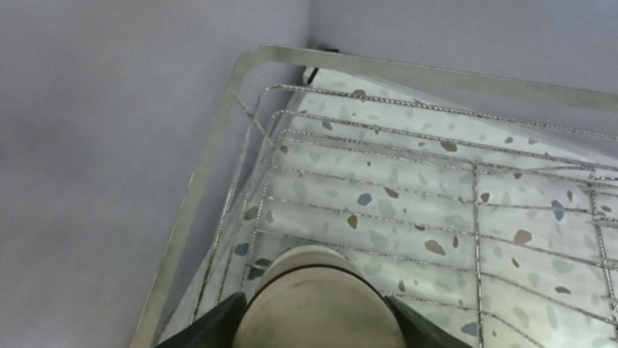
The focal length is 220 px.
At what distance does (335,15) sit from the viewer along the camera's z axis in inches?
9.49

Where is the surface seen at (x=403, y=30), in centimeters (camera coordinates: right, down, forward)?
(9.9, -15.1, 22.6)

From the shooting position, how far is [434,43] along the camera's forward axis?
225 millimetres

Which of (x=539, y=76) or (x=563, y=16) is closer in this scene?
(x=563, y=16)

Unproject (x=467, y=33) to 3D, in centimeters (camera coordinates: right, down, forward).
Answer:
(15.1, -13.4, 20.6)

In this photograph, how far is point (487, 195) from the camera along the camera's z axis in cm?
22.7

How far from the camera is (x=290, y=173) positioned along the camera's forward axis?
0.23 metres

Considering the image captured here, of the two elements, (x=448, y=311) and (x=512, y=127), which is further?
(x=512, y=127)

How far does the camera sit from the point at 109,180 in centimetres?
10.9

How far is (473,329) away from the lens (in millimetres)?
192

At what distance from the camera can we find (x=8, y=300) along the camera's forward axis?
0.09 meters

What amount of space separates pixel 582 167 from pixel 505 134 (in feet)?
0.44

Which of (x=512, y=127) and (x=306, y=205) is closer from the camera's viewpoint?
(x=306, y=205)

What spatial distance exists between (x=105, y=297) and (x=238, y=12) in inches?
8.08

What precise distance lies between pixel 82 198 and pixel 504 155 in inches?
13.95

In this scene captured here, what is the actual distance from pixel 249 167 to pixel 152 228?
5.24 inches

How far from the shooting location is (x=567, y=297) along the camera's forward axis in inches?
7.86

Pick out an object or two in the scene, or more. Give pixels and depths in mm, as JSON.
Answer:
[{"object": "dish rack", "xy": [558, 97], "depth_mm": 137}]
